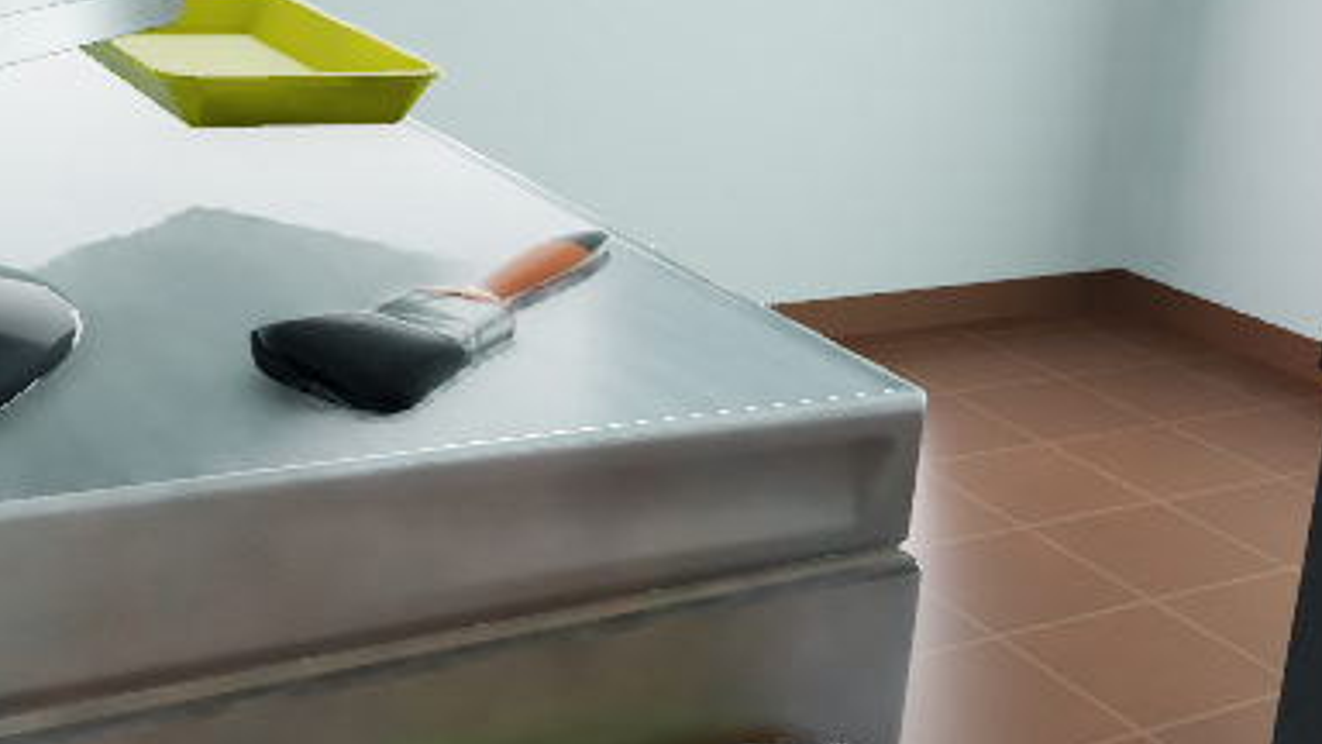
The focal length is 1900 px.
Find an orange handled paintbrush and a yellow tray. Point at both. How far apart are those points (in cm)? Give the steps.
Orange handled paintbrush: at (411, 328), depth ≈ 55.7 cm
Yellow tray: at (225, 36), depth ≈ 102.9 cm
Difference across the image ≈ 23.7 cm
Depth difference = 102.9 − 55.7 = 47.2 cm
Distance = √(difference across the image² + depth difference²) = √(23.7² + 47.2²) = 52.8 cm
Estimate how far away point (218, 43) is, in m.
1.01
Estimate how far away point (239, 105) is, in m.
0.82
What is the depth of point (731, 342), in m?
0.61
